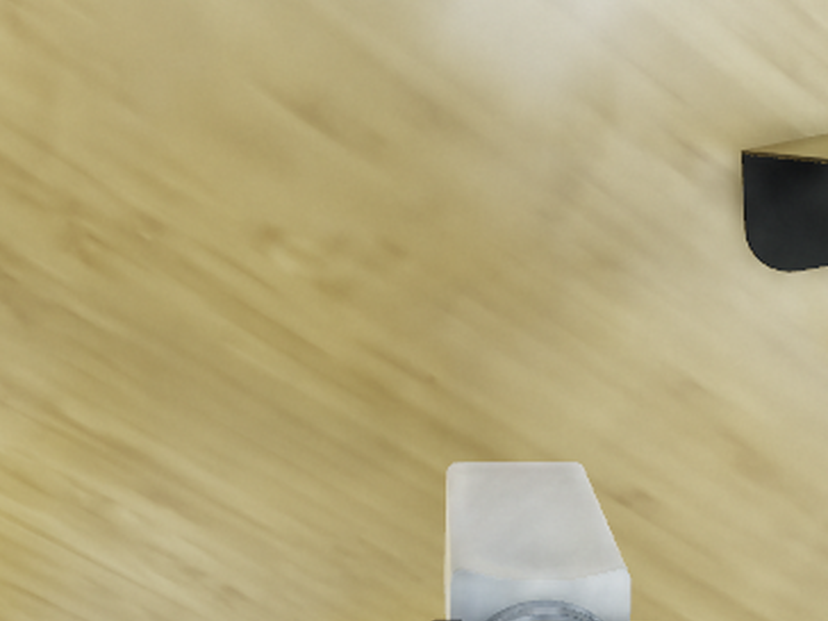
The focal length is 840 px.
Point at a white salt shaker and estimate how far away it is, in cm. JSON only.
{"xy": [517, 558], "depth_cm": 16.7}
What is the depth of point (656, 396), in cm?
27.0
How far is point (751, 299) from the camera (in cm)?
25.9
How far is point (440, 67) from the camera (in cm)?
23.4
